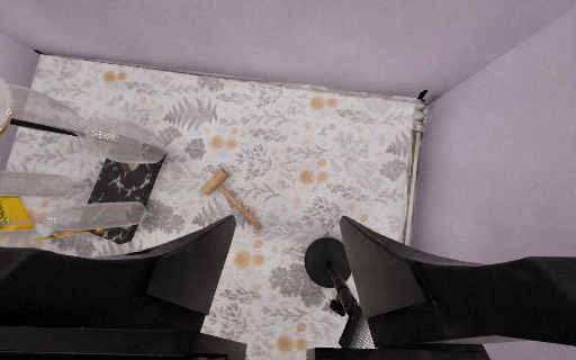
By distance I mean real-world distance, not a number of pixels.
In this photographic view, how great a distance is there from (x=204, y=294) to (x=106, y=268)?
0.066 m

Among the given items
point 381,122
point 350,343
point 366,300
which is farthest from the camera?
point 381,122

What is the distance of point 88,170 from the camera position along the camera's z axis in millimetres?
482

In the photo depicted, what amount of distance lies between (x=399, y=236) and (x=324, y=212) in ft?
0.661

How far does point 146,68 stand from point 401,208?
0.823 meters

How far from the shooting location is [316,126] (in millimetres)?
458

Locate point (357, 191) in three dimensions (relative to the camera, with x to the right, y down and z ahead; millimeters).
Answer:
(176, 30, 437)

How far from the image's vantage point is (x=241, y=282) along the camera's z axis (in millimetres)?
431

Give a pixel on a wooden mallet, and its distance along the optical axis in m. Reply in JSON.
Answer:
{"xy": [215, 182], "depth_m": 0.431}

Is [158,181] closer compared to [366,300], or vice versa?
[366,300]

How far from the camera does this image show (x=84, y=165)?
0.484m

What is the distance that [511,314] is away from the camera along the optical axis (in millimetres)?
38

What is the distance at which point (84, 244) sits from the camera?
1.519 feet

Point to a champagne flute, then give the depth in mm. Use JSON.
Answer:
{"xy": [72, 222], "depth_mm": 276}

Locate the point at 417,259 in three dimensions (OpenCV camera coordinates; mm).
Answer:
(50, 30, 66)

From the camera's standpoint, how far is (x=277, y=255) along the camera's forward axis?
0.433m

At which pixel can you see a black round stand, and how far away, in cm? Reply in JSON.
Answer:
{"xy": [333, 261], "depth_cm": 40.3}

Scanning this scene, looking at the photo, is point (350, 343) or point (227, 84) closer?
point (350, 343)

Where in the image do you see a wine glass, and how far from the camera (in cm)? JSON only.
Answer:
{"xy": [124, 134], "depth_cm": 28.5}

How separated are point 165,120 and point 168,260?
0.546 m

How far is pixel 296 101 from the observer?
468 mm
